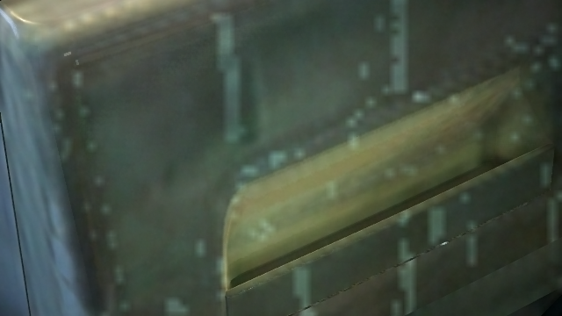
200 mm — is the surface at (180, 114) closer than that to the camera?
=> No
Now find how far the surface at (87, 18) is from the surface at (180, 114).
=> The vector from the surface at (180, 114) to the surface at (87, 18) has a length of 43 mm.
Can you estimate how far the surface at (10, 65) is from the surface at (393, 207)?
=> The direct distance between the surface at (393, 207) and the surface at (10, 65) works out to 170 mm.
Which one is farther, camera-wise: the surface at (393, 207) or the surface at (311, 43)?
=> Looking at the surface at (393, 207) and the surface at (311, 43), the one further back is the surface at (393, 207).
Measure the straight-line distance from the surface at (39, 315) to the surface at (311, 43).
=> The surface at (311, 43) lies at a distance from the surface at (39, 315) of about 132 mm.
